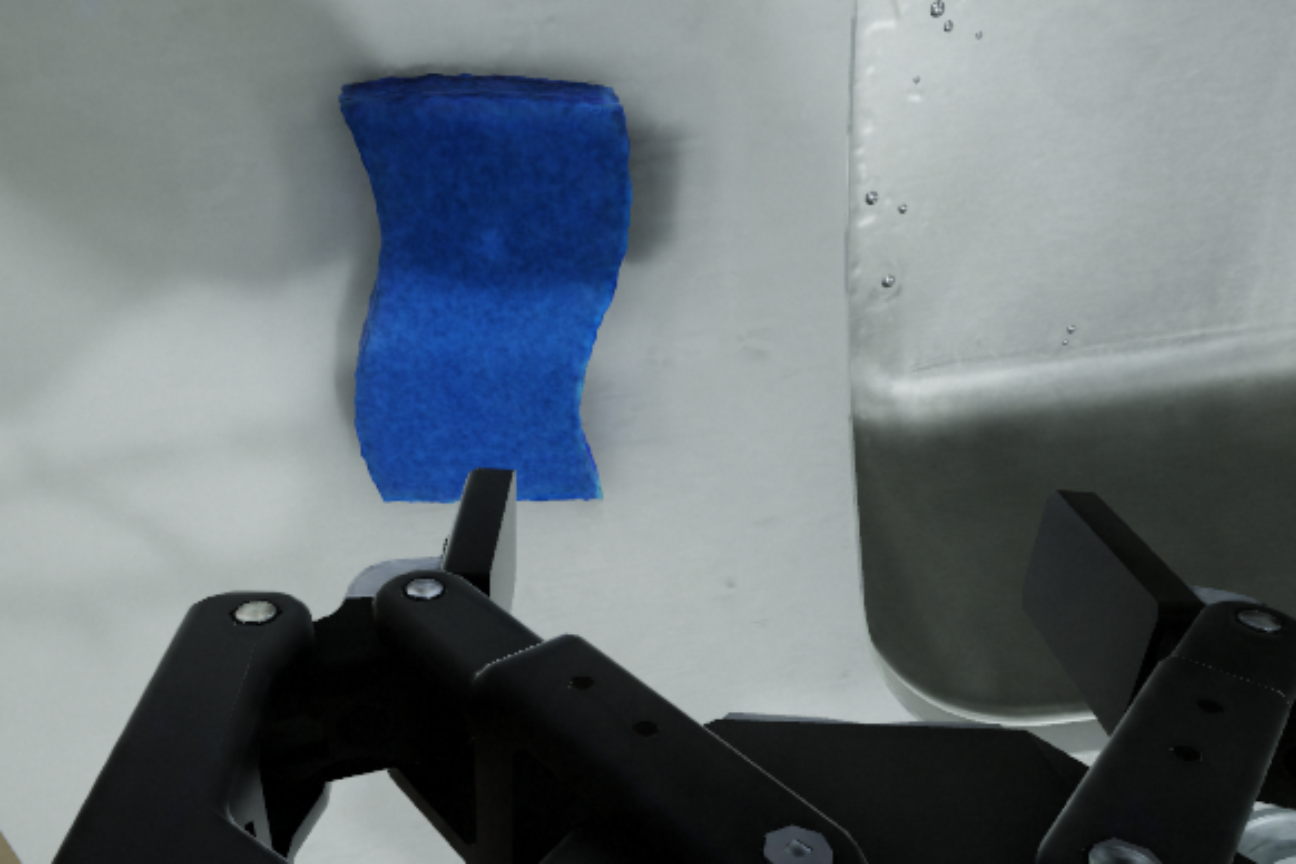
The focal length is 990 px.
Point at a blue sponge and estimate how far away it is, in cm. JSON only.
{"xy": [526, 197], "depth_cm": 25.0}
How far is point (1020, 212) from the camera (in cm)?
51.2
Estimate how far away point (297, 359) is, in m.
0.299
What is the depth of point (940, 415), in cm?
56.1
